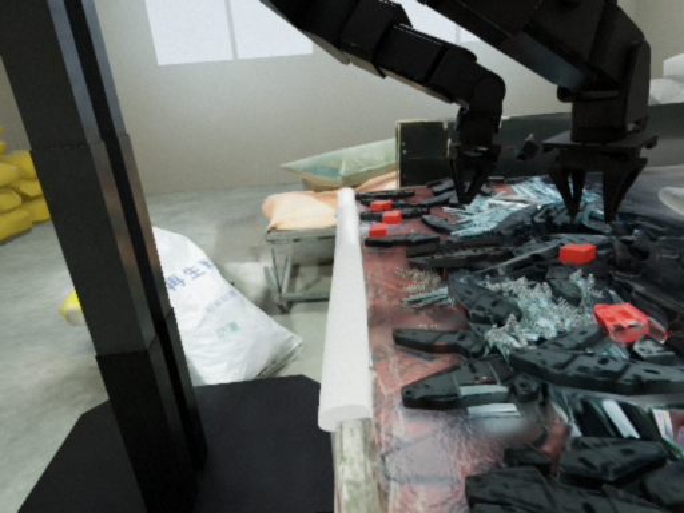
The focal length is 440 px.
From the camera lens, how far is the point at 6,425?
143.5cm

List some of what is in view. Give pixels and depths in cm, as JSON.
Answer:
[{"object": "red block", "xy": [585, 249], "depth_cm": 55.7}, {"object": "dark angular block", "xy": [525, 452], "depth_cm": 30.3}, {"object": "white tube", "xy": [346, 298], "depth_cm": 52.8}]

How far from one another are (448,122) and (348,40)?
1.256 feet

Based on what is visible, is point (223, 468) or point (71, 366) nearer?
point (223, 468)

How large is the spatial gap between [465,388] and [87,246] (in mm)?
532

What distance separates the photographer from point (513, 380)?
35.8cm

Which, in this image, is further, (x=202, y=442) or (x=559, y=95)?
(x=202, y=442)

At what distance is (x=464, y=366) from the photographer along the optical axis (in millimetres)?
392

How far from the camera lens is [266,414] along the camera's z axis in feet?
3.378

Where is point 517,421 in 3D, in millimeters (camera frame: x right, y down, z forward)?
(139, 130, 346)

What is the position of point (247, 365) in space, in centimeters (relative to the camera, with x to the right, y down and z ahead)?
(-30.9, 35.7, 143.8)

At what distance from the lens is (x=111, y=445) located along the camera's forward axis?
974 millimetres

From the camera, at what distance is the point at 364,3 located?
0.759 meters

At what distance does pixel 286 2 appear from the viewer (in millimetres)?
783

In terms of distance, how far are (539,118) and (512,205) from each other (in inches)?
13.78

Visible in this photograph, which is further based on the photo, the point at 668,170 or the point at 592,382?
the point at 668,170

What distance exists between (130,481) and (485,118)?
37.59 inches

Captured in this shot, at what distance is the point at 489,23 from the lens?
33.5 cm
